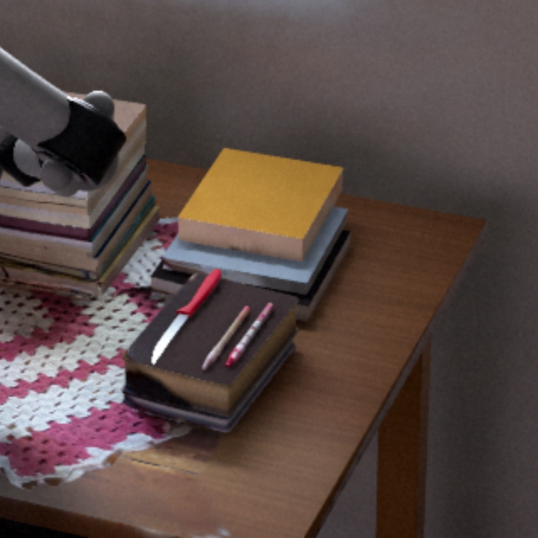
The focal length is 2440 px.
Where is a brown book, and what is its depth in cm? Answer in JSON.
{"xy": [184, 382], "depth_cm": 289.6}
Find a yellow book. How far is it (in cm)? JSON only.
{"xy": [273, 209], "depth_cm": 319.7}
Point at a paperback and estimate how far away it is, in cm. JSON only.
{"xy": [121, 259], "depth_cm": 320.7}
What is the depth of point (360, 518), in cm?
386.3
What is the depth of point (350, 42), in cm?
343.0
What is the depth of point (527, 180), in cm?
345.8
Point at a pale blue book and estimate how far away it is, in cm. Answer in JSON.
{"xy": [283, 271], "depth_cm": 313.1}
